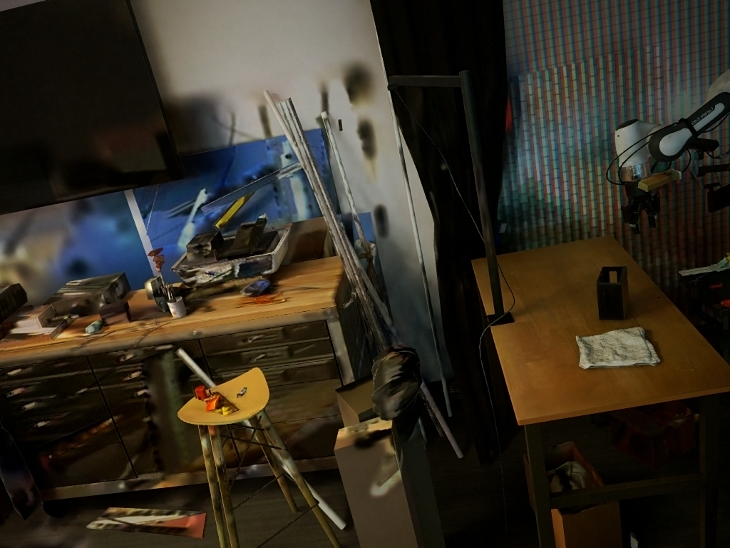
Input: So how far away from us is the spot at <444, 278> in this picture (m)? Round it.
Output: 3.0
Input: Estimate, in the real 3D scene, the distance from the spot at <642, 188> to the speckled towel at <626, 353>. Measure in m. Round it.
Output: 0.5
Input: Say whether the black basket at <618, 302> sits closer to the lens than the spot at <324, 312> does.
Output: Yes.
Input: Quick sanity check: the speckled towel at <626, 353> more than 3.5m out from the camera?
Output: No.
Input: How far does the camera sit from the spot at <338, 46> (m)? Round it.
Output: 3.0
